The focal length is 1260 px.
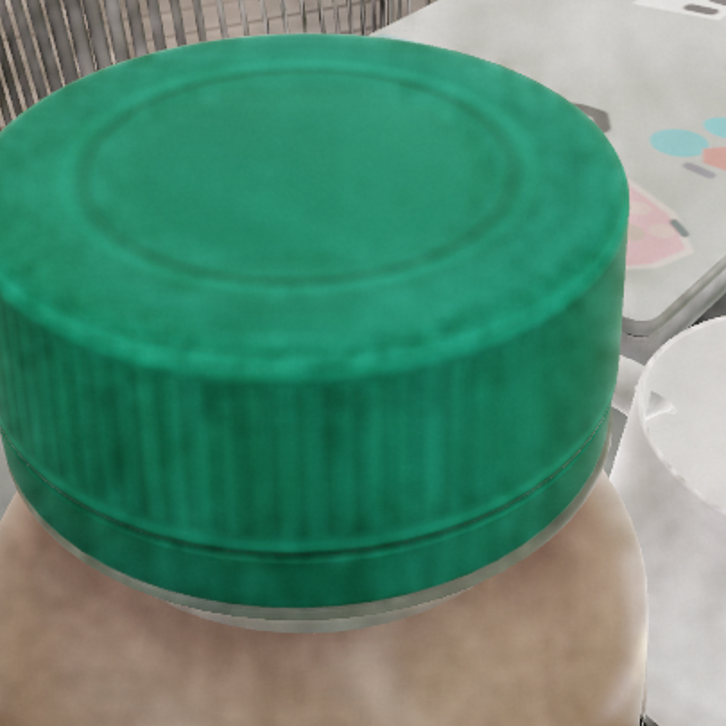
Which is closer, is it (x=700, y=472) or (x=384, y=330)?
(x=384, y=330)

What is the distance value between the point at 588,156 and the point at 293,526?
0.094 ft

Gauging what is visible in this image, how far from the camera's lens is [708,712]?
0.28 metres

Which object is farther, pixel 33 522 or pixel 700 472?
pixel 700 472

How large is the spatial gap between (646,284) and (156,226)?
1.260ft

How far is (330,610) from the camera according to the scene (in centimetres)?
7.0

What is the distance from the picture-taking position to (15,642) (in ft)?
0.28

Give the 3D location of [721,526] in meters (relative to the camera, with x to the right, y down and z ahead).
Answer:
(0.074, 0.033, 0.257)

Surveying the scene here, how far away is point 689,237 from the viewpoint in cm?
46.1

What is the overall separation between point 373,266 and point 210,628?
0.085 ft

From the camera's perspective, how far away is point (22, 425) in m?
0.07

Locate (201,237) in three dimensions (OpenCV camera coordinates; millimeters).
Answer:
(-9, -7, 69)

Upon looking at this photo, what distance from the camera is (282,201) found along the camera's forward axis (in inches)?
2.83

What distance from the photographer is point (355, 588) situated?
6.9 centimetres

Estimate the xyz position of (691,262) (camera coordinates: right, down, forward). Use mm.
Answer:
(116, -36, 448)

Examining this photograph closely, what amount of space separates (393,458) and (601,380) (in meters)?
0.02

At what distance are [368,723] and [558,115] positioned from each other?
0.04 m

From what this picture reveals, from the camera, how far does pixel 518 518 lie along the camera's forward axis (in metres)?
0.07

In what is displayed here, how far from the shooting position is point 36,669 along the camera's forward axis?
0.270ft

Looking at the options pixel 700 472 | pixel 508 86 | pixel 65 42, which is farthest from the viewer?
pixel 65 42

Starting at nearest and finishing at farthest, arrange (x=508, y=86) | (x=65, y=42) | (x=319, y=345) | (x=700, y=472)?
(x=319, y=345) → (x=508, y=86) → (x=700, y=472) → (x=65, y=42)
